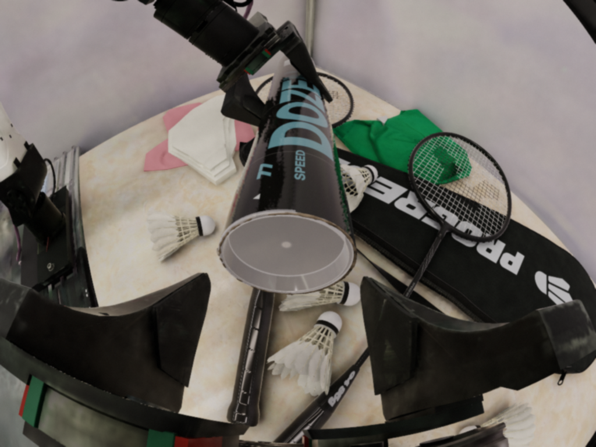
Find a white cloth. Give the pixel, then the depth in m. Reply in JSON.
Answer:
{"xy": [195, 132], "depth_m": 0.450}

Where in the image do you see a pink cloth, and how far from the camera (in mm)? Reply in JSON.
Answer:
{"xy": [159, 153], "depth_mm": 435}

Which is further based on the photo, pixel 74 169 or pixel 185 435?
pixel 74 169

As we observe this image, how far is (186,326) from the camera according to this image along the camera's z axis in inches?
4.30

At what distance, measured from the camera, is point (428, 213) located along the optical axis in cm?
33.8

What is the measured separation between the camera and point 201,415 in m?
0.21

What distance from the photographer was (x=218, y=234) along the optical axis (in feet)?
1.12

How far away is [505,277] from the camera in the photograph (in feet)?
0.91

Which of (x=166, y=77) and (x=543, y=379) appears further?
(x=166, y=77)

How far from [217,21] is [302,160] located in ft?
0.63

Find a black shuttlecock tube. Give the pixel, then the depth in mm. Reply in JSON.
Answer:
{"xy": [293, 116], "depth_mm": 172}

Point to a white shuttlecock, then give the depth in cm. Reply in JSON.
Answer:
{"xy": [314, 371], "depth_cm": 19.9}

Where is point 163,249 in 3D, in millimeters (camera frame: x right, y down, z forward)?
(-164, 32, 290)

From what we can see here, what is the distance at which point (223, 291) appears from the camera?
29.6cm

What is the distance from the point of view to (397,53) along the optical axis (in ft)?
1.64

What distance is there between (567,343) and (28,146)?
18.90 inches

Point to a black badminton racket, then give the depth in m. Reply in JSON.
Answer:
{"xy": [444, 226], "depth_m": 0.306}

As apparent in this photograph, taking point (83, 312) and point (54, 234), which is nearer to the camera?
point (83, 312)

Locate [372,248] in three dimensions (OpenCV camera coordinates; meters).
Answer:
(0.098, 0.033, 0.335)

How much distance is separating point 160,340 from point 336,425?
0.22 m

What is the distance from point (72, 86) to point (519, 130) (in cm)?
95.9

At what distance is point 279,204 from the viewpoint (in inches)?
4.17
